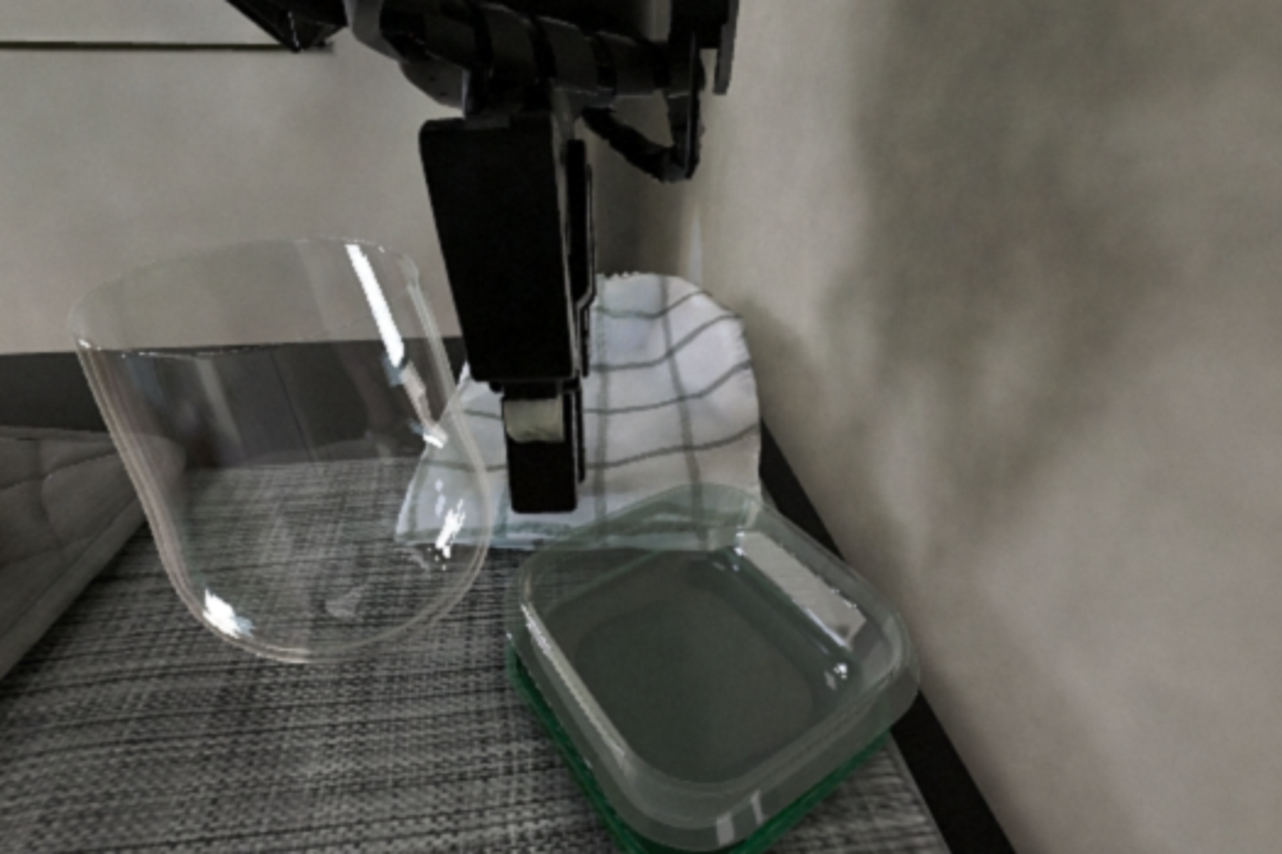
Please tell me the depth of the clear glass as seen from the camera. 11.5 cm
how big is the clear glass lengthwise 11.6 cm
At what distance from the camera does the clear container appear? 17.9 cm
